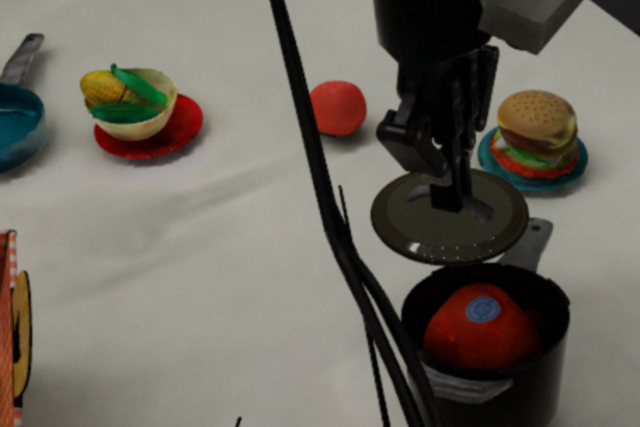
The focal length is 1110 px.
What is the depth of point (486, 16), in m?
0.609
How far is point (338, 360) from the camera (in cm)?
82.4
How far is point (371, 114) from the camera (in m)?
1.057
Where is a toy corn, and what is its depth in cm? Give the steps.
Pixel: (110, 104)
Opposite edges: (110, 122), (134, 73)
Apparent size = sqrt((134 - 110)**2 + (122 - 73)**2) = 55 px
Physical size ~ 5.0 cm
Depth = focal length * physical size / apparent size = 1110 * 5.0 / 55 = 100.9 cm
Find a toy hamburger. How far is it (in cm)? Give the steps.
Pixel: (531, 111)
Opposite edges: (496, 117), (576, 117)
Apparent size = 576 - 496 = 80 px
Physical size ~ 6.9 cm
Depth = focal length * physical size / apparent size = 1110 * 6.9 / 80 = 95.7 cm
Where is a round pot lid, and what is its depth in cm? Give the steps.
Pixel: (491, 209)
Opposite edges: (372, 223), (528, 213)
Apparent size = sqrt((528 - 372)**2 + (223 - 213)**2) = 156 px
Physical size ~ 11.0 cm
Depth = focal length * physical size / apparent size = 1110 * 11.0 / 156 = 78.3 cm
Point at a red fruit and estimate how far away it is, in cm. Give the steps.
Pixel: (334, 118)
Opposite edges: (333, 80), (346, 134)
Apparent size = sqrt((346 - 333)**2 + (134 - 80)**2) = 56 px
Physical size ~ 5.1 cm
Depth = focal length * physical size / apparent size = 1110 * 5.1 / 56 = 101.1 cm
